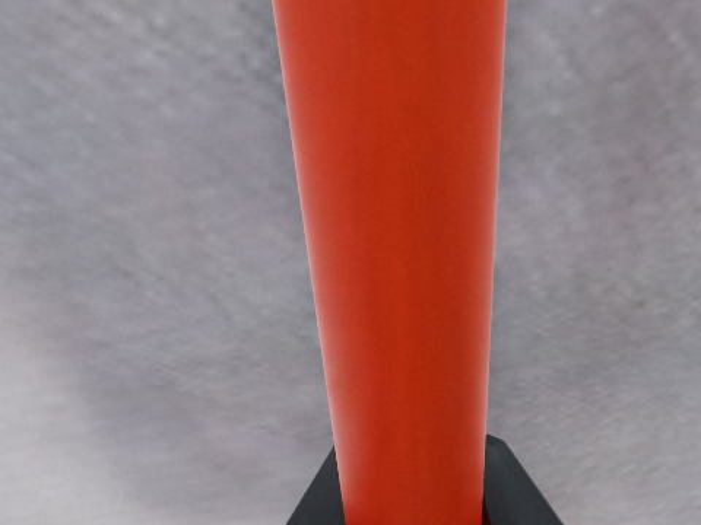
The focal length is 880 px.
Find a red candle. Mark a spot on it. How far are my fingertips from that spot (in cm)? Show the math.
Where the fingertips would meet: pixel (412, 488), depth ≈ 9.7 cm
Red candle: pixel (416, 76), depth ≈ 4.0 cm
Forward = object depth - fingertip depth = 4.0 - 9.7 = -5.7 cm
Right of the fingertips ≈ -0.2 cm
Down from the fingertips ≈ -4.1 cm
Straight-line distance = √(forward² + right² + down²) = √((-5.7)² + (-0.2)² + (-4.1)²) = 7.0 cm
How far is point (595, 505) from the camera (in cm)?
12.2
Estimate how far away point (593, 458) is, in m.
0.114
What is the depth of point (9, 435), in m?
0.109
